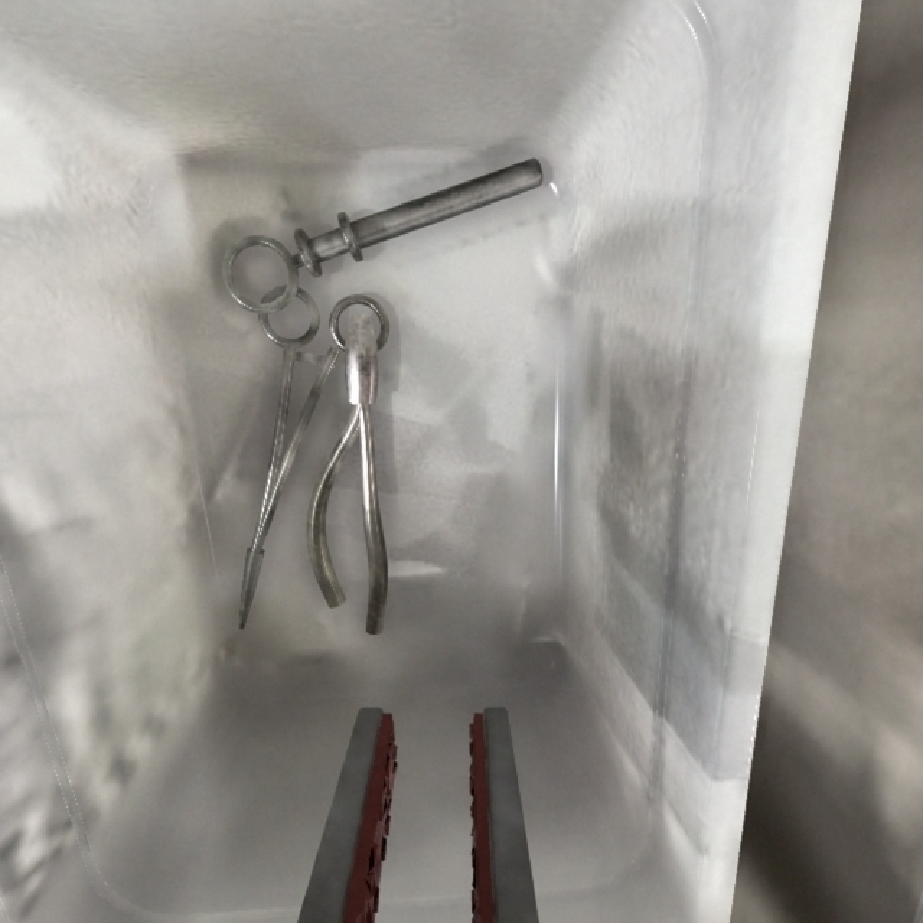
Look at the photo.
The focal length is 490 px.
the ring handled syringe @ 392,227 distance (gripper tips) = 170mm
forward gap from the gripper tips along the approach axis to the steel forceps @ 365,380 = 111mm
wrist-cam vertical offset from the gripper's centerline to the steel forceps @ 365,380 = up 65mm
